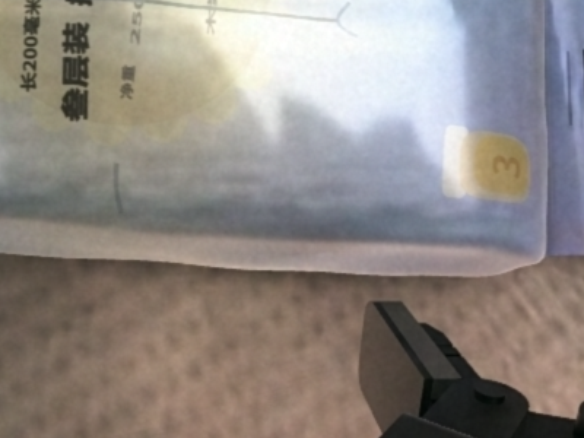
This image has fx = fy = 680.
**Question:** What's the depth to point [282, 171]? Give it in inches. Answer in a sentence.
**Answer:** Point [282, 171] sits 6.3 in from the camera.

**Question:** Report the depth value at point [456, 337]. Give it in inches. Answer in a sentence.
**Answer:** Point [456, 337] lies at roughly 8.9 in from the camera.

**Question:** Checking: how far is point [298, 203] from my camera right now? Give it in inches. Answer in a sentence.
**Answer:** Point [298, 203] is at a depth of 6.3 in.

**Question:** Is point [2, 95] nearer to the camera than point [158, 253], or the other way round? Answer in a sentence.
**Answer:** Depth-wise, of point [158, 253] and point [2, 95], the nearer is point [2, 95].

